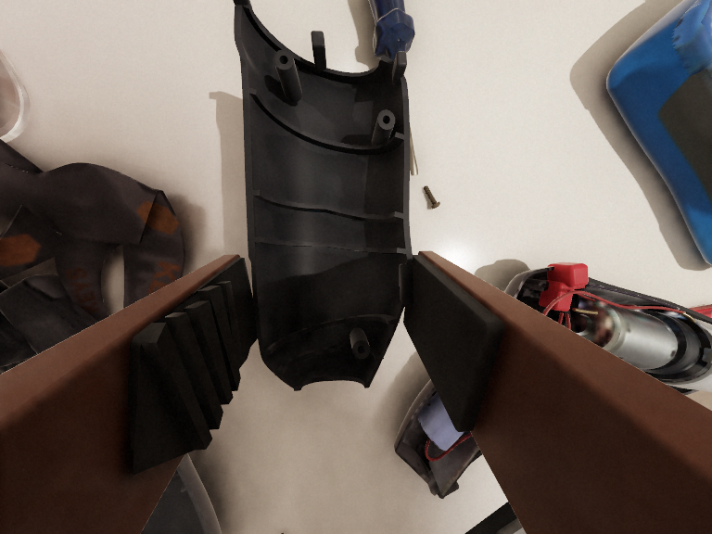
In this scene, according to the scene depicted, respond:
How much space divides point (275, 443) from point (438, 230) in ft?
0.48

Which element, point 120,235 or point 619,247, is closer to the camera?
point 120,235

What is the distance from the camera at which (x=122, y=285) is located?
10.3 centimetres

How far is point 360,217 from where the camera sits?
0.07 metres

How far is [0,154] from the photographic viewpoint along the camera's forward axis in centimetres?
8.6

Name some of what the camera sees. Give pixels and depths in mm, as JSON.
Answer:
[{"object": "black housing", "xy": [302, 280], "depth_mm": 77}]

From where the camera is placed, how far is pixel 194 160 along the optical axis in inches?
3.99

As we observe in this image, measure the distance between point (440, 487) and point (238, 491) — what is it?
0.352 feet

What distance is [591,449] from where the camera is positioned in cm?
2.1

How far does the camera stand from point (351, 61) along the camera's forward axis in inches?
4.10

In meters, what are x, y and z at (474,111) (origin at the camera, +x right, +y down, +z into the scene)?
(0.062, -0.082, 0.111)

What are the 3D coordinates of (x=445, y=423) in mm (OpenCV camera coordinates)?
(40, 70, 95)

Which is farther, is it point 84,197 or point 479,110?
point 479,110

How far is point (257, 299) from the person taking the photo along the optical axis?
60 millimetres

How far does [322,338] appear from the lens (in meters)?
0.08

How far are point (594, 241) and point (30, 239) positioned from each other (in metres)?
0.27

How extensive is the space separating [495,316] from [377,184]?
0.184 feet

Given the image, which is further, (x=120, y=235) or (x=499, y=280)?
(x=499, y=280)
